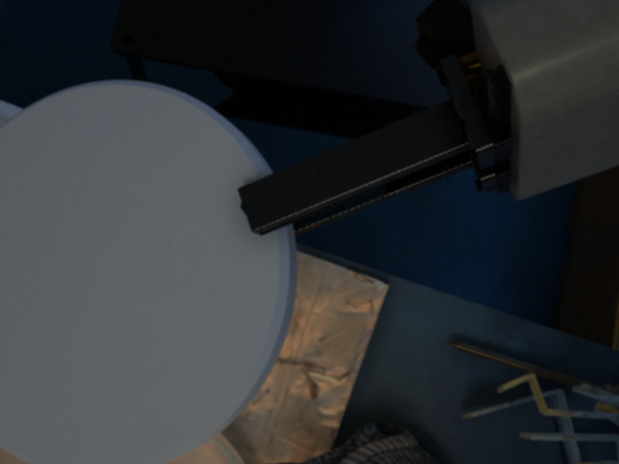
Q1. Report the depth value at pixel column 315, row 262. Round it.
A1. 44 cm

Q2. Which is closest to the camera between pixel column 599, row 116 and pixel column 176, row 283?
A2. Pixel column 599, row 116

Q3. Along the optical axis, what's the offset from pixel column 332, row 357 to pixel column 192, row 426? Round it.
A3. -12 cm

